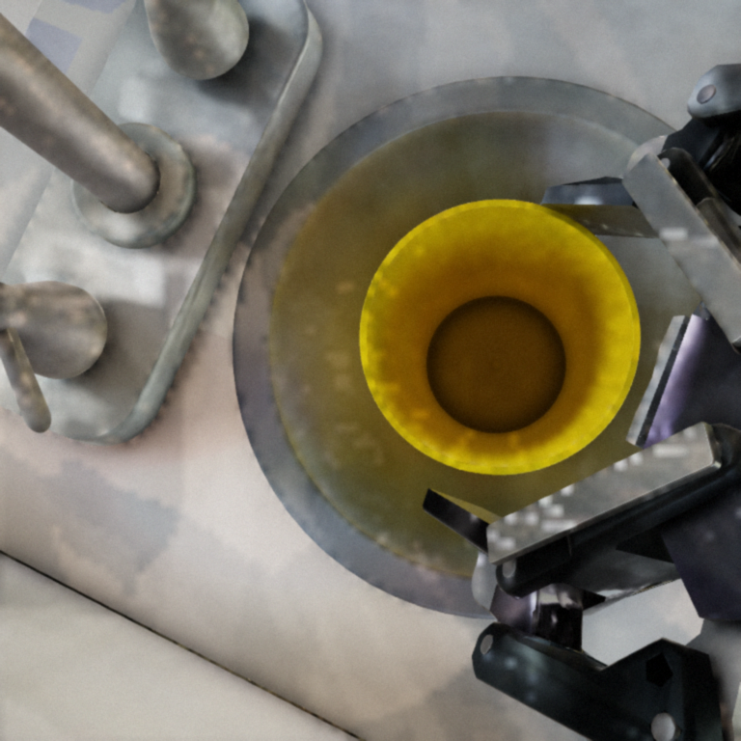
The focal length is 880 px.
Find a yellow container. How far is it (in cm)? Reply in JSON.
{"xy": [465, 323], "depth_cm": 32.7}
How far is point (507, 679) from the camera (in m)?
0.189
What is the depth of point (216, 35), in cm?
24.8
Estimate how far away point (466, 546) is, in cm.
28.8
